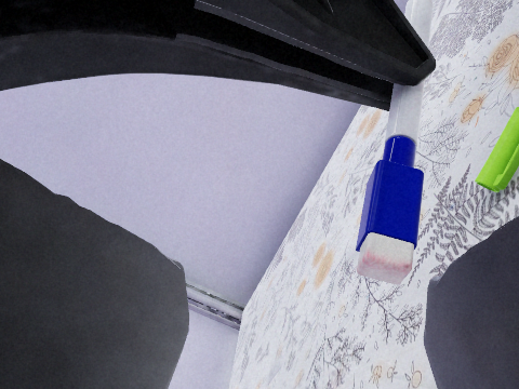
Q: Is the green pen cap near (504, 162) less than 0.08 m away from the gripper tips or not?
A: Nope
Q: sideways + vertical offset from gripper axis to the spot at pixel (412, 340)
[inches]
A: In the gripper frame, pointing the fingers straight at the spot at pixel (412, 340) calls for a shift of 2.1 in right and 5.0 in down.
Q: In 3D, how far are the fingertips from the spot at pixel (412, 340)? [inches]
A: 7.8 in from the fingertips.
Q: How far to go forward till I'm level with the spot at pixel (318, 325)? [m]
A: That'd be 0.268 m.
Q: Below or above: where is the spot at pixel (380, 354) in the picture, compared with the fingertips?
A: In the picture, the spot at pixel (380, 354) is below the fingertips.
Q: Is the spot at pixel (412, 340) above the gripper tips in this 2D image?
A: Nope.
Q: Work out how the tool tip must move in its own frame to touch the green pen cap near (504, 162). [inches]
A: You'd move 3.7 in right, 1.5 in down and 6.4 in forward.
